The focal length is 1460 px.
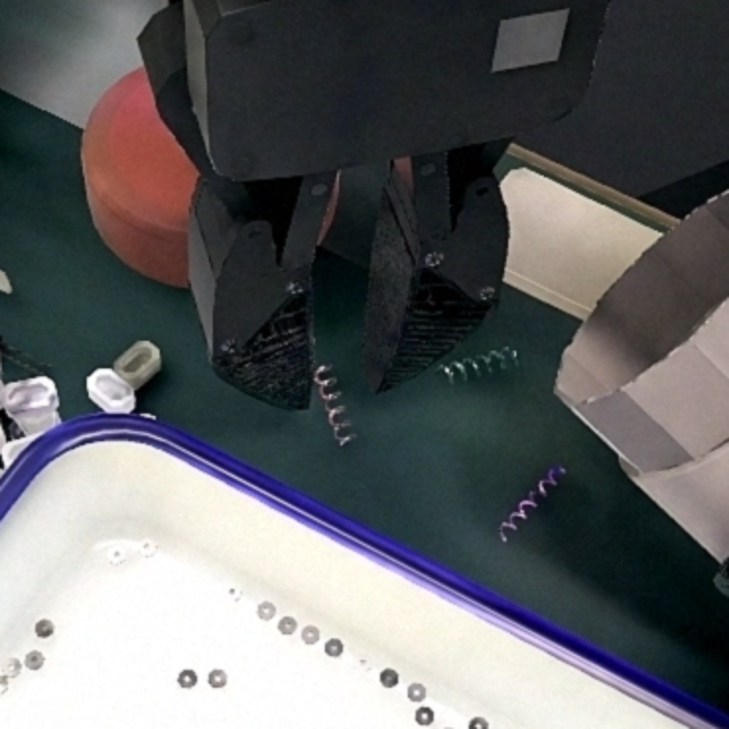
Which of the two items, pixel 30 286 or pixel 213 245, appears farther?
pixel 30 286

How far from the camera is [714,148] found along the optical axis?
1.519 meters

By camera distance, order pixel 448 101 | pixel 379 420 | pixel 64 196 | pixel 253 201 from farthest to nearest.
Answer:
pixel 64 196 > pixel 379 420 > pixel 253 201 > pixel 448 101

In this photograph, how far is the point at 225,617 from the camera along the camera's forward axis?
385 millimetres

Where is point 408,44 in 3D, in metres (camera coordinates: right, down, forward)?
(0.008, -0.060, 0.272)

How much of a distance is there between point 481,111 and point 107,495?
16.0 cm

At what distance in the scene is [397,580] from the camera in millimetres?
372

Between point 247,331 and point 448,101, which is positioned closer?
point 448,101

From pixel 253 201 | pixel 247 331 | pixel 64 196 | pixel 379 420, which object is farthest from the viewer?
pixel 64 196

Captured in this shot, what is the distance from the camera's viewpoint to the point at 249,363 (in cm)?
36.9

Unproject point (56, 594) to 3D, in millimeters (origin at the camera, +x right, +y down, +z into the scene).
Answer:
(-82, 61, 385)

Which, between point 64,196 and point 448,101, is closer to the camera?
point 448,101

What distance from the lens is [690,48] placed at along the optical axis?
160.1 cm

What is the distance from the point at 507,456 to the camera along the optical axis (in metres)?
0.421

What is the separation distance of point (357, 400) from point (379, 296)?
4.9 centimetres

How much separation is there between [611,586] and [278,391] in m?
0.106

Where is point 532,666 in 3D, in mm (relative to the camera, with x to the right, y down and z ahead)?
(42, 76, 364)

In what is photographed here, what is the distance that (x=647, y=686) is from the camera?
35.7 centimetres

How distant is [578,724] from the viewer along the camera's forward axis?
0.364 meters

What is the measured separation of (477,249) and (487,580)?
0.317 feet

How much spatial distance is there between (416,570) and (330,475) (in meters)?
0.053

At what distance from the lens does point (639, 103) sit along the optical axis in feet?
5.084

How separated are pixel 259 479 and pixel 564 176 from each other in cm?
16.5
